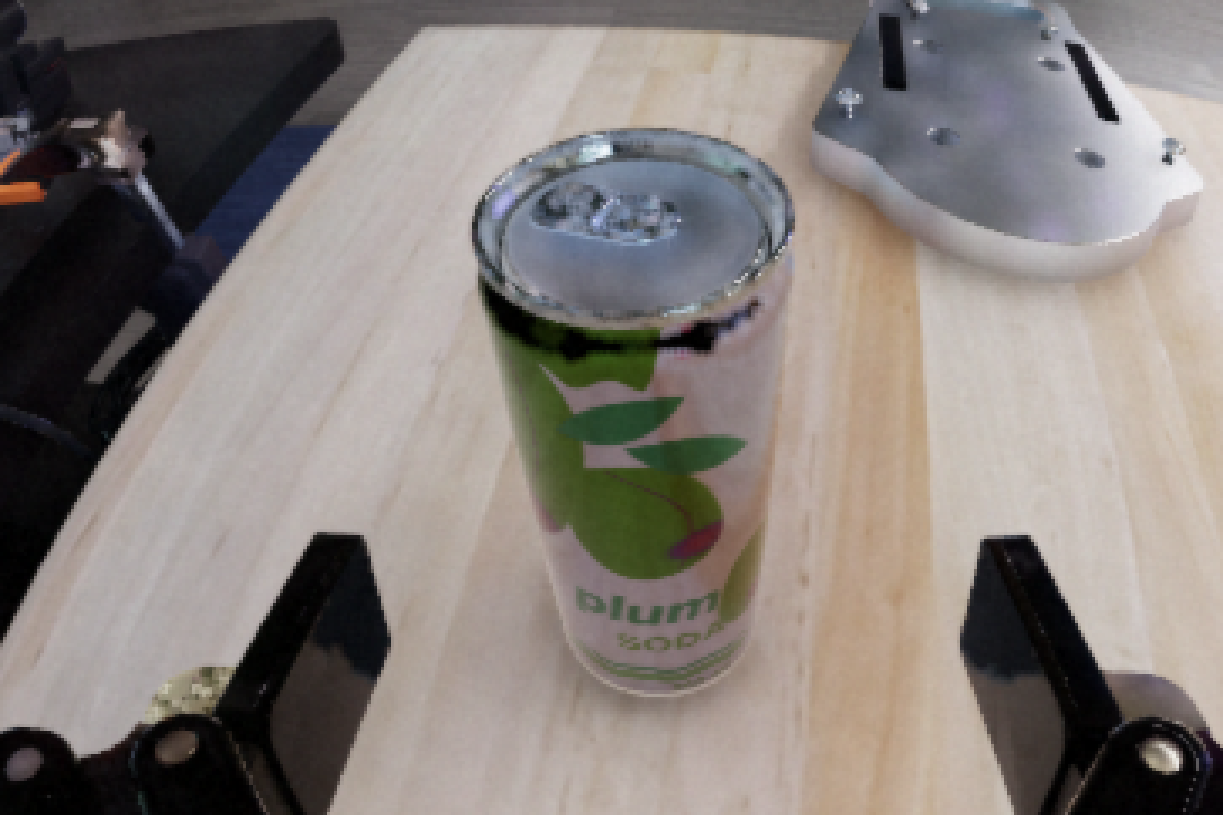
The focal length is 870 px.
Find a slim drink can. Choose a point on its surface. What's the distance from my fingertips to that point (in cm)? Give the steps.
Where the fingertips would meet: pixel (674, 539), depth ≈ 13.0 cm
Slim drink can: pixel (638, 250), depth ≈ 13.3 cm
Ahead = object depth - fingertip depth = 13.3 - 13.0 = 0.3 cm
Right of the fingertips ≈ -0.6 cm
Down from the fingertips ≈ -4.4 cm
Distance = √(ahead² + right² + down²) = √(0.3² + (-0.6)² + (-4.4)²) = 4.5 cm
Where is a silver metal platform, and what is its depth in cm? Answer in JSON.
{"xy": [1029, 146], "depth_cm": 36.5}
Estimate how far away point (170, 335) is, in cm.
40.3
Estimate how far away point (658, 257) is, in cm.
13.2
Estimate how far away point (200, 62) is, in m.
0.45
